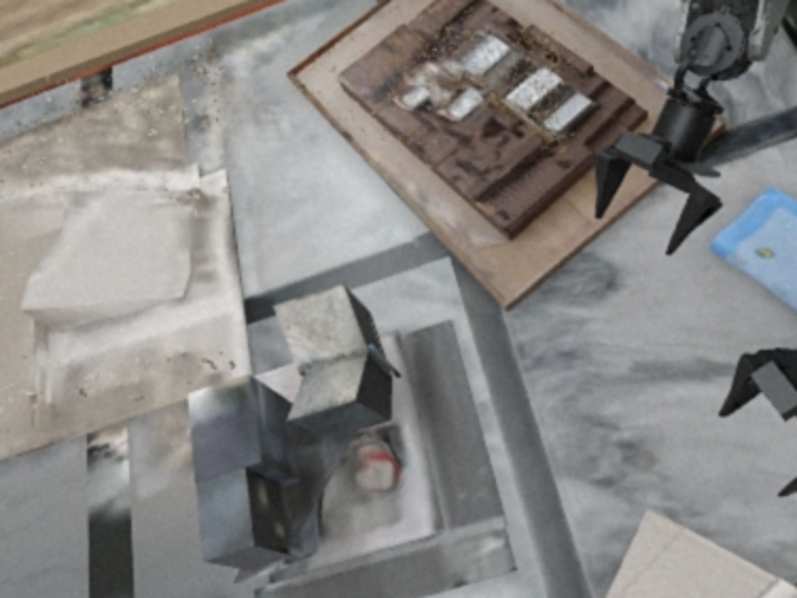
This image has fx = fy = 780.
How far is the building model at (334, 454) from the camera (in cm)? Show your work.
Real size ≈ 37.4 cm
Edge pixels: (197, 494), (476, 414)
Size in the image = √((476 − 197)² + (494 − 414)²) = 290 px
Depth = focal length × real size / size in the image = 780 × 37.4 / 290 = 100.6 cm
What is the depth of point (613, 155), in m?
0.882
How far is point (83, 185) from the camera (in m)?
1.418
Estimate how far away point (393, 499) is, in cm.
102.9
